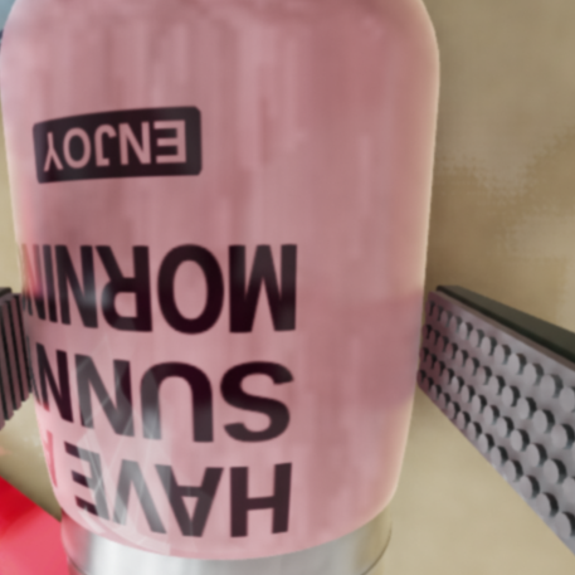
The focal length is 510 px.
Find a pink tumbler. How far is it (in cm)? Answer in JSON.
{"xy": [200, 278], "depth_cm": 7.1}
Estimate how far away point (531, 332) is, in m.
0.075
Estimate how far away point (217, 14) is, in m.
0.064
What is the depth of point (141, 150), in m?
0.068
